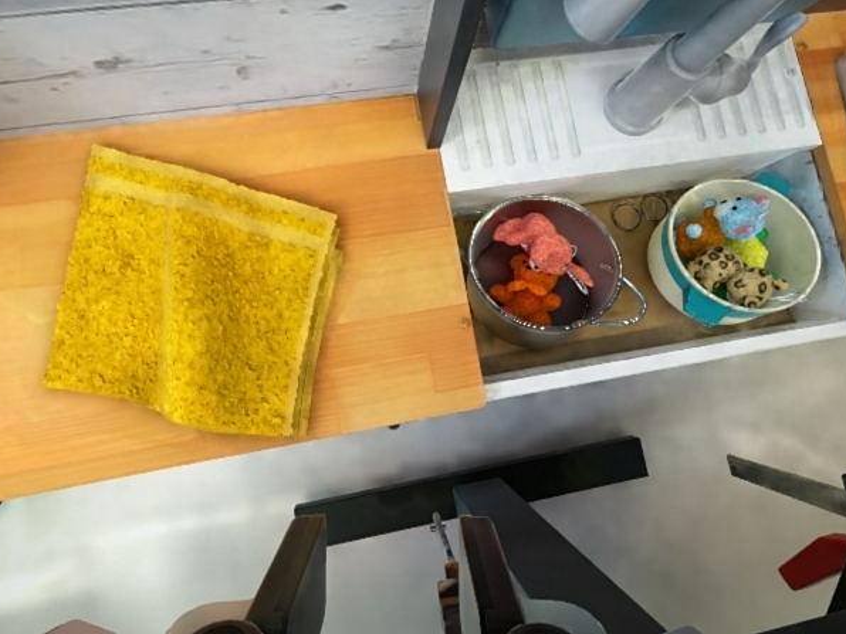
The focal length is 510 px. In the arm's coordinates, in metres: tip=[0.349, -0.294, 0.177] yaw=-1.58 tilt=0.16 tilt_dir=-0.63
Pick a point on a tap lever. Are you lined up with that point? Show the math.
Tap lever: pixel (782, 34)
Going straight down, the gripper lands at: (370, 417)
Gap right in the image ≈ 0.259 m
Gap up in the image ≈ 0.248 m
Image right, in the arm's axes = (cos(yaw), sin(yaw)) = (cos(-1.58), sin(-1.58)) = (-0.009, -1.000)
Image up, in the arm's axes = (-sin(yaw), cos(yaw)) = (1.000, -0.009)
Move = gap right · image right + gap up · image up = 0.259 · (-0.009, -1.000) + 0.248 · (1.000, -0.009) = (0.246, -0.261) m
Target = tip + move = (0.349, -0.294) + (0.246, -0.261) = (0.595, -0.555) m
Distance to move = √(0.246² + (-0.261)²) = 0.359 m
Lined up (within 0.02 m)? 0.359 ≥ 0.02, so no
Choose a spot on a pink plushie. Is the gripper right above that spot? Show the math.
Pink plushie: pixel (540, 240)
Going straight down, the gripper lands at: (370, 417)
Gap right in the image ≈ 0.139 m
Gap up in the image ≈ 0.137 m
Image right, in the arm's axes = (cos(yaw), sin(yaw)) = (cos(-1.58), sin(-1.58)) = (-0.009, -1.000)
Image up, in the arm's axes = (-sin(yaw), cos(yaw)) = (1.000, -0.009)
Move = gap right · image right + gap up · image up = 0.139 · (-0.009, -1.000) + 0.137 · (1.000, -0.009) = (0.136, -0.140) m
Target = tip + move = (0.349, -0.294) + (0.136, -0.140) = (0.485, -0.434) m
Distance to move = √(0.136² + (-0.140)²) = 0.195 m
Lined up (within 0.02 m)? 0.195 ≥ 0.02, so no
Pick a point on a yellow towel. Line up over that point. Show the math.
Yellow towel: pixel (205, 258)
Going straight down, the gripper lands at: (370, 417)
Gap right in the image ≈ -0.108 m
Gap up in the image ≈ 0.105 m
Image right, in the arm's axes = (cos(yaw), sin(yaw)) = (cos(-1.58), sin(-1.58)) = (-0.009, -1.000)
Image up, in the arm's axes = (-sin(yaw), cos(yaw)) = (1.000, -0.009)
Move = gap right · image right + gap up · image up = -0.108 · (-0.009, -1.000) + 0.105 · (1.000, -0.009) = (0.106, 0.107) m
Target = tip + move = (0.349, -0.294) + (0.106, 0.107) = (0.455, -0.187) m
Distance to move = √(0.106² + 0.107²) = 0.151 m
Lined up to begin with (within 0.02 m)? 0.151 ≥ 0.02, so no
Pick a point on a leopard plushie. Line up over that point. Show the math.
Leopard plushie: pixel (748, 282)
Going straight down, the gripper lands at: (370, 417)
Gap right in the image ≈ 0.305 m
Gap up in the image ≈ 0.102 m
Image right, in the arm's axes = (cos(yaw), sin(yaw)) = (cos(-1.58), sin(-1.58)) = (-0.009, -1.000)
Image up, in the arm's axes = (-sin(yaw), cos(yaw)) = (1.000, -0.009)
Move = gap right · image right + gap up · image up = 0.305 · (-0.009, -1.000) + 0.102 · (1.000, -0.009) = (0.099, -0.306) m
Target = tip + move = (0.349, -0.294) + (0.099, -0.306) = (0.448, -0.600) m
Distance to move = √(0.099² + (-0.306)²) = 0.322 m
Lined up to begin with (within 0.02 m)? 0.322 ≥ 0.02, so no
